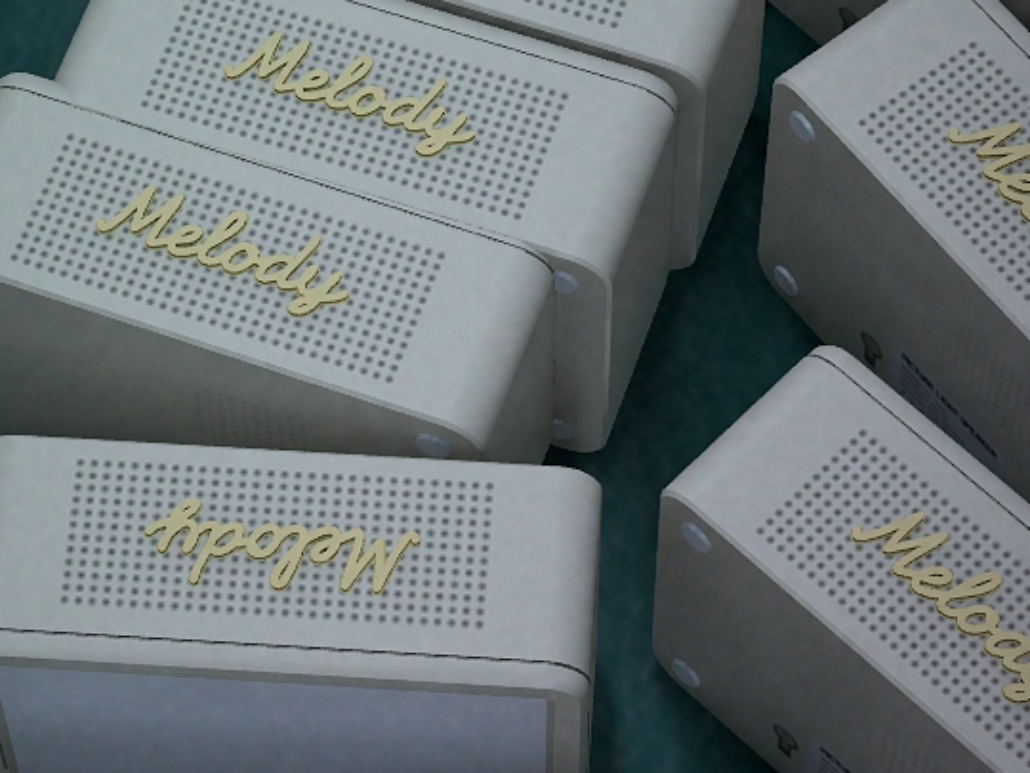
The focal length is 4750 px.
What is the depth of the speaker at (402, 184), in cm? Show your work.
True size: about 15.4 cm
Edges: (63, 57), (665, 283)
Size in the image = sqrt((665 - 63)^2 + (283 - 57)^2) = 643 px
Depth = focal length * true size / size in the image = 4750 * 15.4 / 643 = 113.8 cm
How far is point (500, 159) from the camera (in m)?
1.087
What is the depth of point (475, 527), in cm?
104.4
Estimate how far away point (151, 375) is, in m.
1.090
